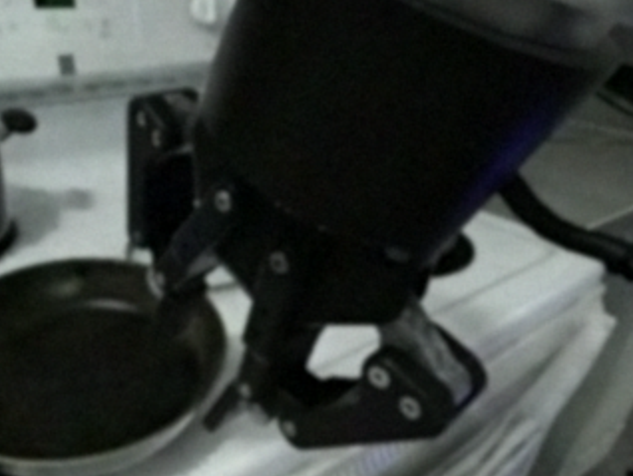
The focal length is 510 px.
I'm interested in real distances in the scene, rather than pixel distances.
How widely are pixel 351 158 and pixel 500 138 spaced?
0.025 m

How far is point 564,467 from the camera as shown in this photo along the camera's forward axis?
1.400m

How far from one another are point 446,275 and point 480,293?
41 millimetres

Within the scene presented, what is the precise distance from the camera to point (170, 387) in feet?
1.057

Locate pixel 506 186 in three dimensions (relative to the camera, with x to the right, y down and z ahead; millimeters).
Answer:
(36, -11, 122)

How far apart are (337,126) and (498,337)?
1.363ft

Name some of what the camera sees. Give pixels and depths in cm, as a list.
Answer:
- black frying pan (12, 367): 30.5 cm

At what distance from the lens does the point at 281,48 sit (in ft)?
0.317

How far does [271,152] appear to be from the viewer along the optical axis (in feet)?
0.345

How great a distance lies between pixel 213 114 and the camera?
11.4cm

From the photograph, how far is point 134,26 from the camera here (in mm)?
677

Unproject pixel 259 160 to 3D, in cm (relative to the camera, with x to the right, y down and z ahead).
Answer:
(-1.4, -1.6, 10.7)

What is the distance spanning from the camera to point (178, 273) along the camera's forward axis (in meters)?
0.178

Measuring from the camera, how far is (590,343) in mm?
566

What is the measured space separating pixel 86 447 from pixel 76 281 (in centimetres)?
14.9
